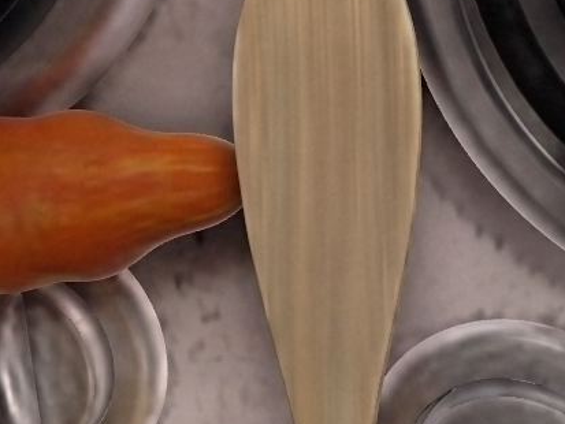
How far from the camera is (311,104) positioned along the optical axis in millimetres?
139

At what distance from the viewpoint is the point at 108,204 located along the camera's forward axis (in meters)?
0.151

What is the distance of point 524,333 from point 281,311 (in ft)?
0.143

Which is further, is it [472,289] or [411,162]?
[472,289]

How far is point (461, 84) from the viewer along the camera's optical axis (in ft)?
0.457

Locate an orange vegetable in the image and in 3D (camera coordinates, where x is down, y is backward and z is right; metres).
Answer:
(142, 189), at (-0.004, -0.152, -0.023)

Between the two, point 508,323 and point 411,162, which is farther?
point 508,323

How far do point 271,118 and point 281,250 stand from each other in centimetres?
2.0

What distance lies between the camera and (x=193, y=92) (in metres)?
0.170

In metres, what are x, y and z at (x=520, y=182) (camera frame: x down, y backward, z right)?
(-0.004, -0.139, 0.036)

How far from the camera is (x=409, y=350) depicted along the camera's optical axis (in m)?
0.164

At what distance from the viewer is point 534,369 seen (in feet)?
0.499

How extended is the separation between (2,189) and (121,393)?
0.167 feet

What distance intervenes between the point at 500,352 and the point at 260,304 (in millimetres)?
45

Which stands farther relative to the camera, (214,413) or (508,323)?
(214,413)

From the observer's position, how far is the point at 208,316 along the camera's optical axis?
17.7 cm

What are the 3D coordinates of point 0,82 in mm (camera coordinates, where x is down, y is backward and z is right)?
(-23, -169, -51)

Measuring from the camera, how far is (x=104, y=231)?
15.2cm
